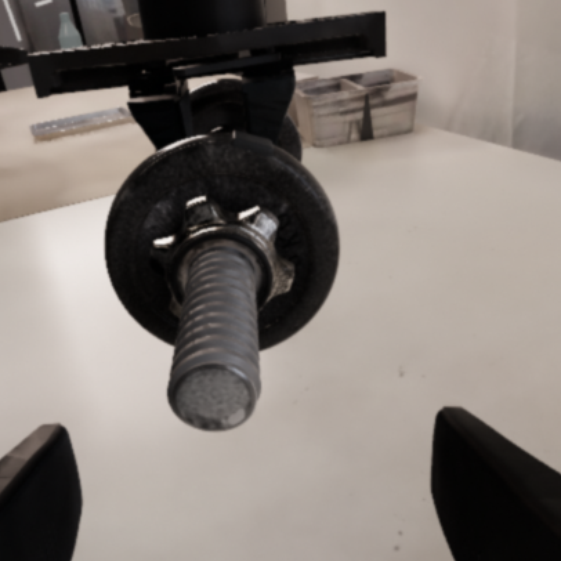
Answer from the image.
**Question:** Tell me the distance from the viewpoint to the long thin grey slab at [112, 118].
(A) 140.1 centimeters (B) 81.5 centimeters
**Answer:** (A) 140.1 centimeters

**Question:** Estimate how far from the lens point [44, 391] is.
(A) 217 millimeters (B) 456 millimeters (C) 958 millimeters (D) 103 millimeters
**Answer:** (B) 456 millimeters

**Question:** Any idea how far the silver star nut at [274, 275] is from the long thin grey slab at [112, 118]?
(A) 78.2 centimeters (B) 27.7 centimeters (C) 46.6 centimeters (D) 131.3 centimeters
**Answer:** (D) 131.3 centimeters

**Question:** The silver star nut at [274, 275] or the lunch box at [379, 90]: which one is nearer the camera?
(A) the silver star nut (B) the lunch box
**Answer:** (A) the silver star nut

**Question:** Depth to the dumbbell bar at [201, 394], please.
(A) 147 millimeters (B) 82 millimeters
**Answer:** (A) 147 millimeters

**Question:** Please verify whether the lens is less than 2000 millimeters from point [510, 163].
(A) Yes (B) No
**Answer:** (A) Yes

